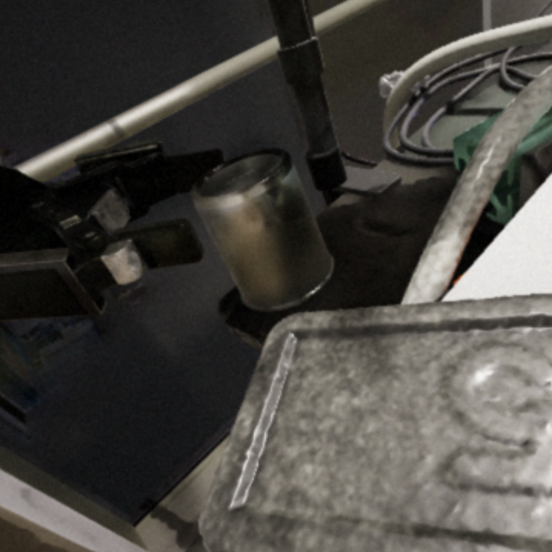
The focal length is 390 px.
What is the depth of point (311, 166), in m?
0.299
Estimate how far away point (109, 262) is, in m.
0.176
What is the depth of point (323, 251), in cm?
22.9
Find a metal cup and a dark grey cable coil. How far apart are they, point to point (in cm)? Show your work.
Metal cup: at (269, 192), depth ≈ 18.7 cm
Dark grey cable coil: at (506, 63), depth ≈ 39.7 cm
Gap across the image ≈ 29.0 cm
Depth gap = 39.7 − 18.7 = 21.0 cm
Total distance = √(gap across the image² + depth gap²) = √(29.0² + 21.0²) = 35.8 cm
